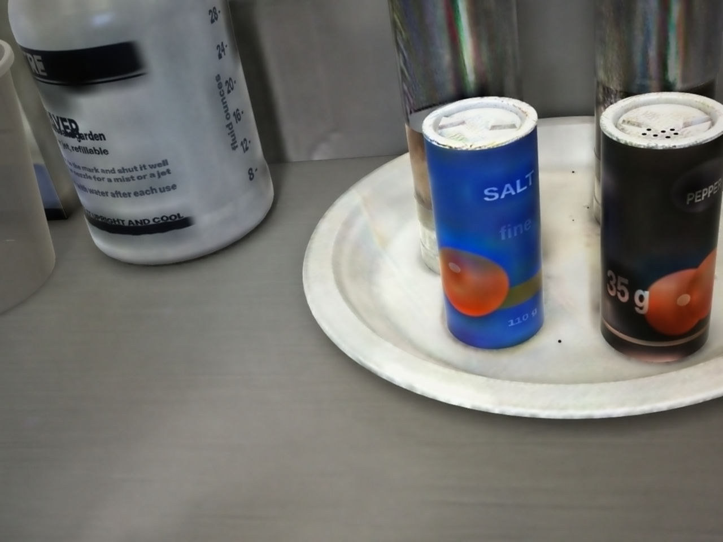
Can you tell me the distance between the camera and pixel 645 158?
0.27 meters

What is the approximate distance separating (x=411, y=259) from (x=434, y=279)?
0.067ft

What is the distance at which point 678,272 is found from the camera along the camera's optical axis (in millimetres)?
288

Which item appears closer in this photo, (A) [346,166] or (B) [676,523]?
(B) [676,523]

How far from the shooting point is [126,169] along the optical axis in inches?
15.53

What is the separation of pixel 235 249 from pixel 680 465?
0.792ft

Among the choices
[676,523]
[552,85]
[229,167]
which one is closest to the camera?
[676,523]

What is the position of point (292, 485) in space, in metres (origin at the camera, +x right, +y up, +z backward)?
(-0.024, -0.075, -0.293)

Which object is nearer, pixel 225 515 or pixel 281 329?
pixel 225 515

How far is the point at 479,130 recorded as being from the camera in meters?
0.29

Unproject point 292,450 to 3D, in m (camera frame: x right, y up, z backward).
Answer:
(-0.025, -0.065, -0.307)

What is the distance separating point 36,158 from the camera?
0.47 meters

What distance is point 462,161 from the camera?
0.939ft

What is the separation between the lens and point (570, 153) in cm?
44.4

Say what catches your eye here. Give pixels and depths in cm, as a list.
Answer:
- blue salt shaker (502, 196): 29.3 cm
- black pepper shaker (639, 265): 29.0 cm
- spray bottle (146, 69): 37.0 cm

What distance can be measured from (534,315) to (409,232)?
0.10m

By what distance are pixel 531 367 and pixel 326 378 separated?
8.0cm

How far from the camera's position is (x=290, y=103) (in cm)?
48.2
